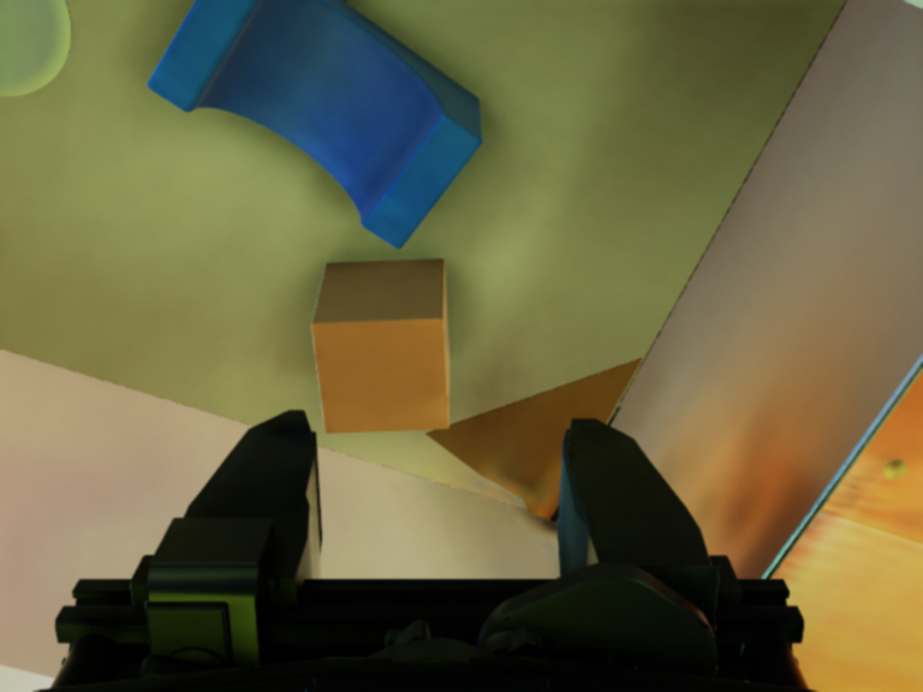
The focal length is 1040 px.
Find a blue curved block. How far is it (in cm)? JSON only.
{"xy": [424, 130], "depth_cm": 20.7}
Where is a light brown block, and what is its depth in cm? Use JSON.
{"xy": [385, 350], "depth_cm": 22.7}
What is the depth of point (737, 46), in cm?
22.5
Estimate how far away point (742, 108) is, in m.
0.232
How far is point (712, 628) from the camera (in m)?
0.134
